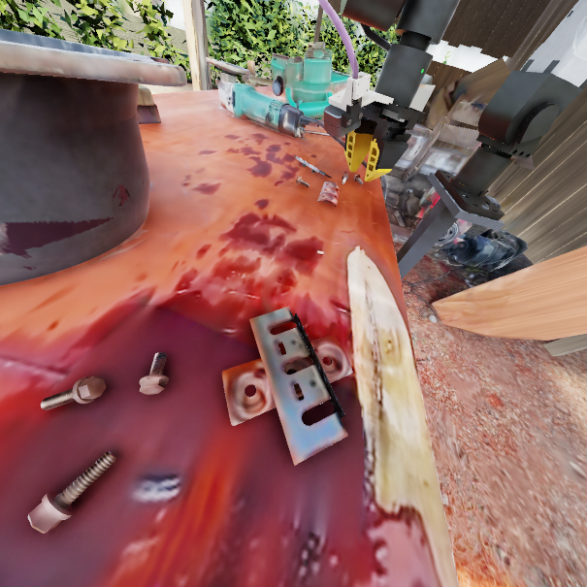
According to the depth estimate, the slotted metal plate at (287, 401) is 9.5 cm from the camera.
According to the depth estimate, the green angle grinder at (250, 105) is 46.7 cm from the camera.
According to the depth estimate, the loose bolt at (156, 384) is 9.0 cm from the camera.
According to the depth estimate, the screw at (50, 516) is 6.0 cm from the camera.
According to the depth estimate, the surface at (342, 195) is 30.9 cm from the camera.
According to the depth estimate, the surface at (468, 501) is 65.2 cm from the camera.
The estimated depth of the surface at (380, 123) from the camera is 26.7 cm.
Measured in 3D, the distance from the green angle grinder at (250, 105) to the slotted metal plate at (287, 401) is 64.7 cm.
